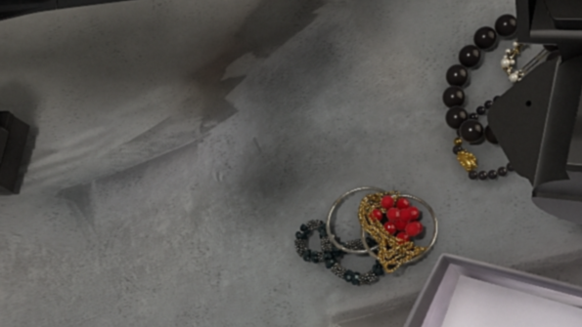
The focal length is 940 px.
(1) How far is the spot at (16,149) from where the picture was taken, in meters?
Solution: 0.772 metres
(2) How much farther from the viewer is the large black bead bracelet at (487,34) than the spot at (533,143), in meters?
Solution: 0.161 metres
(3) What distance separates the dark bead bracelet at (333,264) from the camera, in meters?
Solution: 0.618 metres
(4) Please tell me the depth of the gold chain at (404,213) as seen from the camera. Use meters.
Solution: 0.598 metres
